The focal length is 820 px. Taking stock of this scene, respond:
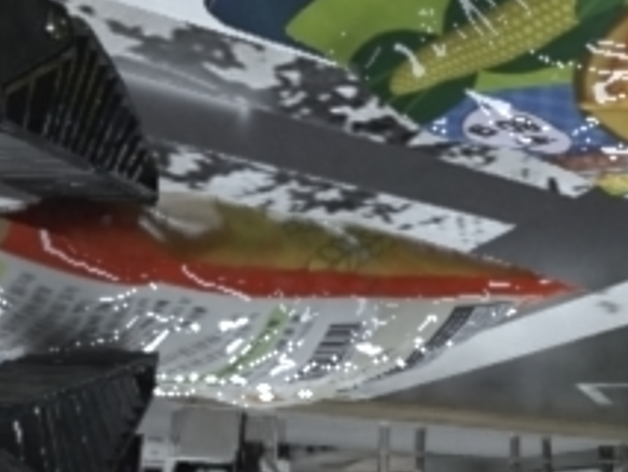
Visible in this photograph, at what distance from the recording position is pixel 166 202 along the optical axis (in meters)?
0.211

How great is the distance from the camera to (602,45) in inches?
8.63

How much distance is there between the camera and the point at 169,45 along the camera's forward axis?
80.58 inches

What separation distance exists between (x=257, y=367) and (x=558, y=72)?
119mm

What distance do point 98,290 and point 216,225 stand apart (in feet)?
0.115

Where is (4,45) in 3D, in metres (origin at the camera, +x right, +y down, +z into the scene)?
(-0.048, -0.029, 0.140)

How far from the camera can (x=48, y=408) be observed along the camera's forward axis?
0.498 feet

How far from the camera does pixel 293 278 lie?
19.6 cm

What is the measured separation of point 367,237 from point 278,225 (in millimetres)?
34

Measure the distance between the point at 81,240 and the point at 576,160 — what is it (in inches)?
7.28

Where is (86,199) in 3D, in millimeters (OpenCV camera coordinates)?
(-47, -7, 183)

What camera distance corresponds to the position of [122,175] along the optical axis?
0.179 metres

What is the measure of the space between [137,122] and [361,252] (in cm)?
6.6

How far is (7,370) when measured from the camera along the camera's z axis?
6.69 inches

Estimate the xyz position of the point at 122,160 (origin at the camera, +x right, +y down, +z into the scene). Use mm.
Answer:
(-39, -15, 182)

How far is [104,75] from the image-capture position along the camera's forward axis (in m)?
0.172

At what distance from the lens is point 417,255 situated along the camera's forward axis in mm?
229
